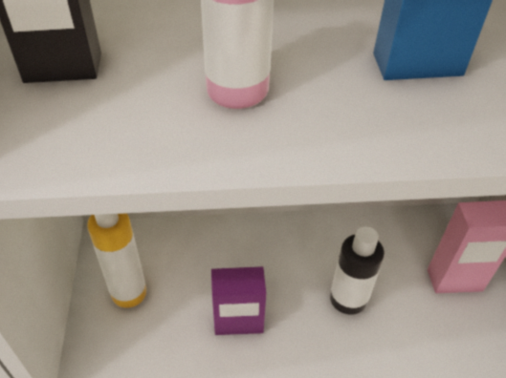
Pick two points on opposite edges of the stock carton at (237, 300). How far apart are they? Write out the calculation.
True size ≈ 6.3 cm
Opposite edges: (212, 302), (265, 299)
Apparent size = √((265 - 212)² + (302 - 299)²) = 53 px
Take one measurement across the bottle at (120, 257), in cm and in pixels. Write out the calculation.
True size ≈ 5.0 cm
Opposite edges: (99, 264), (138, 253)
Apparent size = √((138 - 99)² + (264 - 253)²) = 41 px
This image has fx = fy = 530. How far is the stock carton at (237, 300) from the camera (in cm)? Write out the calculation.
Depth = focal length · true size / apparent size = 530 · 6.3 / 53 = 63.0 cm
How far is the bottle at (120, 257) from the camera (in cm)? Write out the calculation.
Depth = focal length · true size / apparent size = 530 · 5.0 / 41 = 64.6 cm
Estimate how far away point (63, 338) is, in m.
0.706
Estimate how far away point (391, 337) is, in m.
0.681
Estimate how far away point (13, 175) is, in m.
0.381
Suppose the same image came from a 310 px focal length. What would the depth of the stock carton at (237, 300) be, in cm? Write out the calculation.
Depth = focal length · true size / apparent size = 310 · 6.3 / 53 = 36.8 cm
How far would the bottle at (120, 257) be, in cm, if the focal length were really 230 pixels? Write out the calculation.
Depth = focal length · true size / apparent size = 230 · 5.0 / 41 = 28.0 cm
